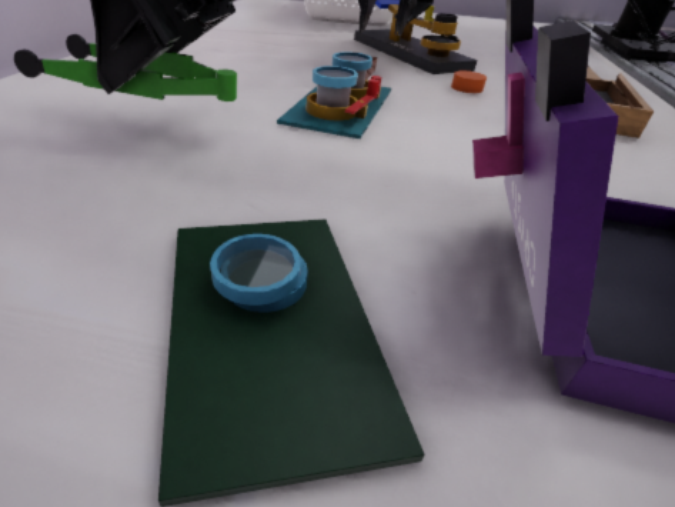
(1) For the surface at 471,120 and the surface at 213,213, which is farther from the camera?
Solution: The surface at 471,120
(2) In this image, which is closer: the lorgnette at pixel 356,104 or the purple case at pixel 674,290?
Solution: The purple case
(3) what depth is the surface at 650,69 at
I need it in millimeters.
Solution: 646 millimetres
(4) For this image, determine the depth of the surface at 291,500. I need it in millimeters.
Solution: 130 millimetres
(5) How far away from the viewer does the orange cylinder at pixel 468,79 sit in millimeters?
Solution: 477 millimetres
